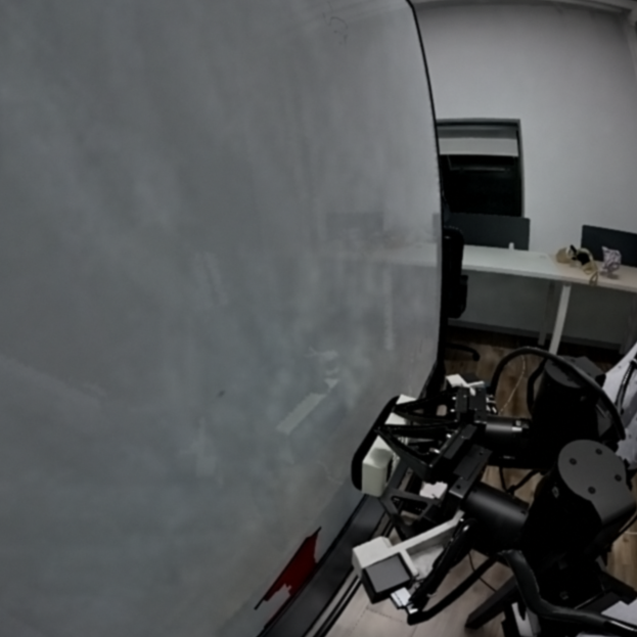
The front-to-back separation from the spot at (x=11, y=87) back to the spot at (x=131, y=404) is 0.071 m.
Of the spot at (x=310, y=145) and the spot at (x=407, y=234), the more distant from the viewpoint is the spot at (x=407, y=234).
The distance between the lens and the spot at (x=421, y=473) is 0.222 m.
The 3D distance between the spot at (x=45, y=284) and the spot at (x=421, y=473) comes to 0.260 m.
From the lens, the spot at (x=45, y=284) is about 0.087 m away.
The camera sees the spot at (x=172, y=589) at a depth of 0.149 m.
